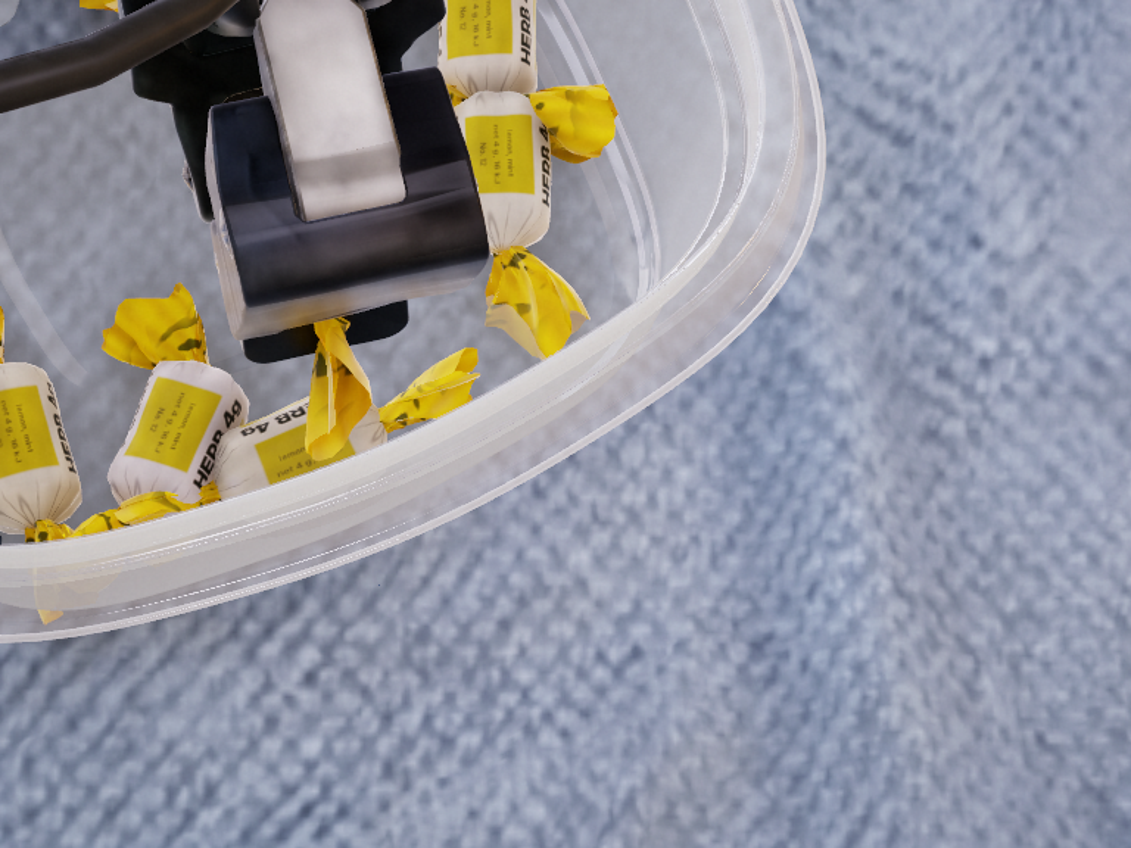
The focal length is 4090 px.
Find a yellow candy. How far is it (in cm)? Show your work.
Pixel: (349, 395)
Edges: (336, 453), (346, 321)
Size in pixels = sqrt((346 - 336)^2 + (453 - 321)^2) = 132 px
Physical size ≈ 1.7 cm
Depth = focal length * physical size / size in pixels = 4090 * 1.7 / 132 = 52.7 cm
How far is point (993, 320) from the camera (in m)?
0.639
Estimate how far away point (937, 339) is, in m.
0.637
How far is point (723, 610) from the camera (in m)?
0.618
